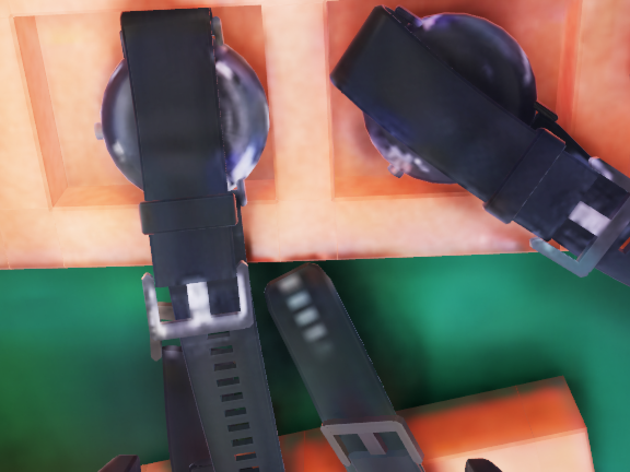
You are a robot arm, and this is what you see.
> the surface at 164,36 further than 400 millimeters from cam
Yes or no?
No
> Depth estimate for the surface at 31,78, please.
The depth is 211 millimeters.
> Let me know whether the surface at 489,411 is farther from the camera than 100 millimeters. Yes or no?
Yes
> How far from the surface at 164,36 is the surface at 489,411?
I get 162 millimeters.
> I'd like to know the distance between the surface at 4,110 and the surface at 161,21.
The distance is about 48 millimeters.
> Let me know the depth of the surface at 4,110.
Around 211 millimeters.
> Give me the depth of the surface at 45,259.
Maybe 230 millimeters.
